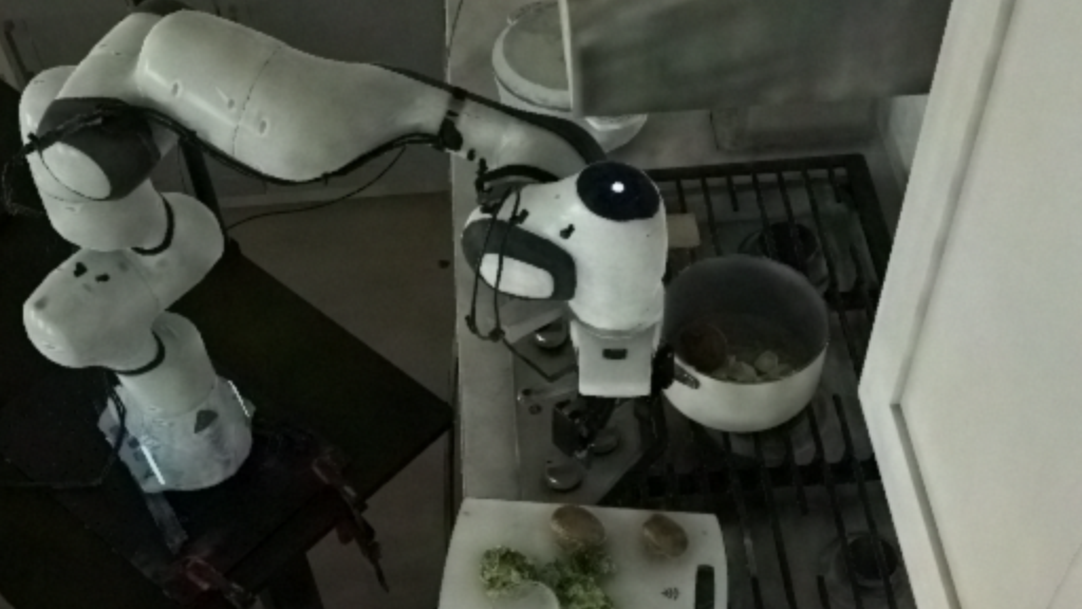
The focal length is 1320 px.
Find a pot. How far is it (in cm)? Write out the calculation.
Position in the image: (738, 303)
Opposite edges: (745, 253), (745, 430)
Size in pixels = 430 − 253 = 177 px
Actual size ≈ 21.9 cm
Depth = focal length × actual size / size in pixels = 1320 × 21.9 / 177 = 163.3 cm
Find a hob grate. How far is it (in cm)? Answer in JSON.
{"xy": [880, 254], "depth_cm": 171.9}
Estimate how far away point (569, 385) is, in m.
1.453
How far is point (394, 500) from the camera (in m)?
2.707
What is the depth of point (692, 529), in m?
1.460
